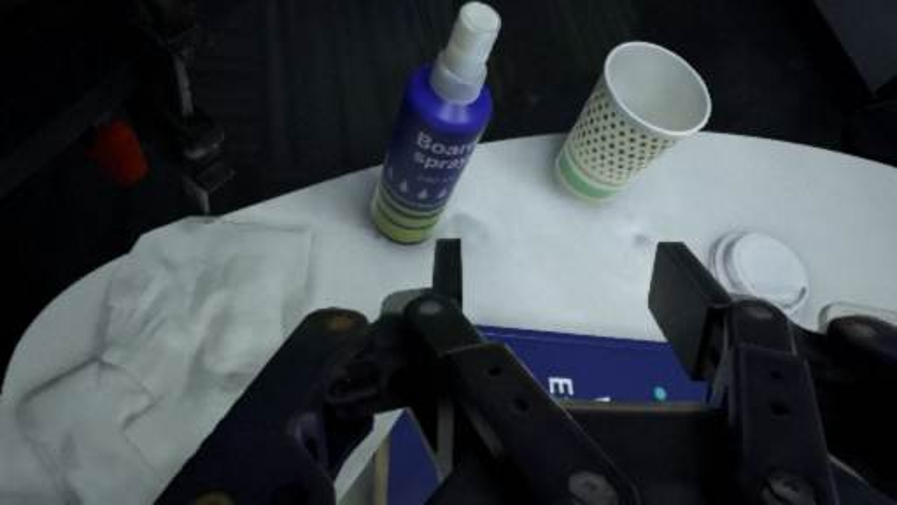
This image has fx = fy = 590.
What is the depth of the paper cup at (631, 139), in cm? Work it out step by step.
Physical span ≈ 12.8 cm
Edge pixels: (600, 203), (674, 54)
Span in pixels = sqrt((674 - 600)^2 + (203 - 54)^2) = 166 px
Depth = focal length * physical span / span in pixels = 590 * 12.8 / 166 = 45.5 cm
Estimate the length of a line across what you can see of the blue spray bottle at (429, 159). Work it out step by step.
Physical span ≈ 4.8 cm
Edge pixels: (391, 142), (462, 174)
Span in pixels = sqrt((462 - 391)^2 + (174 - 142)^2) = 78 px
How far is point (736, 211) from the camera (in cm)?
55.2
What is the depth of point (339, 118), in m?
1.396
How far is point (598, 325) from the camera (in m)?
0.448
